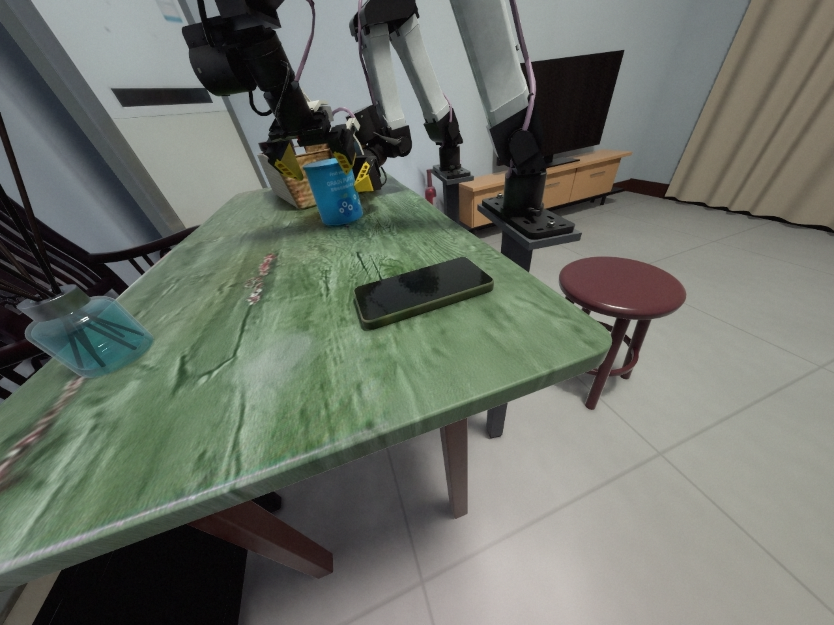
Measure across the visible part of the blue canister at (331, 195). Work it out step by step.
Actual size ~ 8.9 cm
Edge pixels: (314, 199), (355, 190)
Size in the image = sqrt((355 - 314)**2 + (199 - 190)**2) = 42 px
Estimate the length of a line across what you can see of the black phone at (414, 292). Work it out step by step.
Actual size ~ 16.1 cm
Edge pixels: (358, 310), (484, 271)
Size in the image = sqrt((484 - 358)**2 + (310 - 271)**2) = 132 px
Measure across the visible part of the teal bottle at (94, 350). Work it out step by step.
Actual size ~ 7.1 cm
Edge pixels: (77, 309), (105, 374)
Size in the image = sqrt((105 - 77)**2 + (374 - 309)**2) = 71 px
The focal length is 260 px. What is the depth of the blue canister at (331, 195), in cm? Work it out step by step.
Distance = focal length * actual size / size in the image = 260 * 8.9 / 42 = 55.1 cm
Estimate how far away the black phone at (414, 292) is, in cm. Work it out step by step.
Distance = focal length * actual size / size in the image = 260 * 16.1 / 132 = 31.7 cm
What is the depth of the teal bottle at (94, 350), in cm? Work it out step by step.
Distance = focal length * actual size / size in the image = 260 * 7.1 / 71 = 26.0 cm
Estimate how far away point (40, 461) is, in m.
0.21
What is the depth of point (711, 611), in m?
0.57
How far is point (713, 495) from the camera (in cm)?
71.7
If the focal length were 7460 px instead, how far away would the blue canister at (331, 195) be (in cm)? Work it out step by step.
Distance = focal length * actual size / size in the image = 7460 * 8.9 / 42 = 1580.8 cm
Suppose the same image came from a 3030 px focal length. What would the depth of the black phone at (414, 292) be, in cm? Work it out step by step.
Distance = focal length * actual size / size in the image = 3030 * 16.1 / 132 = 369.6 cm
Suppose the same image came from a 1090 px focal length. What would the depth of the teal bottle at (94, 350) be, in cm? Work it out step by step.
Distance = focal length * actual size / size in the image = 1090 * 7.1 / 71 = 109.0 cm
